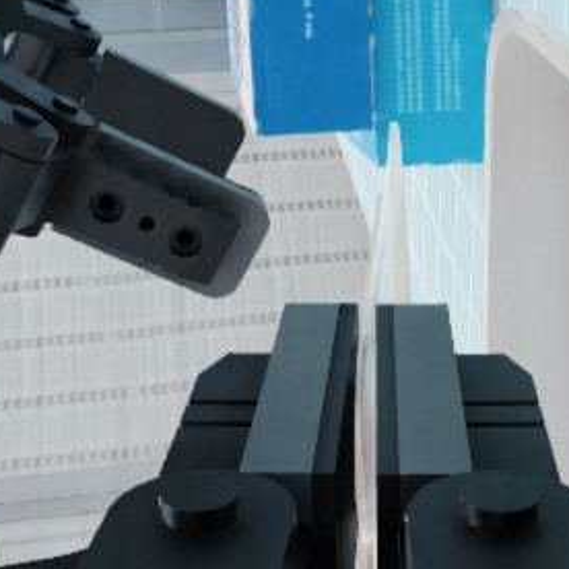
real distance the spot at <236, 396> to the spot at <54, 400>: 134 centimetres.
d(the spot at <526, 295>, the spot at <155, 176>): 13 centimetres.
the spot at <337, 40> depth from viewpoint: 55 centimetres.
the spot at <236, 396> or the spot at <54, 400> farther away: The spot at <54, 400>.
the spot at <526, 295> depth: 36 centimetres.
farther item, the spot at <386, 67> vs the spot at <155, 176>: The spot at <386, 67>.
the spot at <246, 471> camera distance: 9 centimetres.
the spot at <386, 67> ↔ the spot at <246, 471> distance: 47 centimetres.
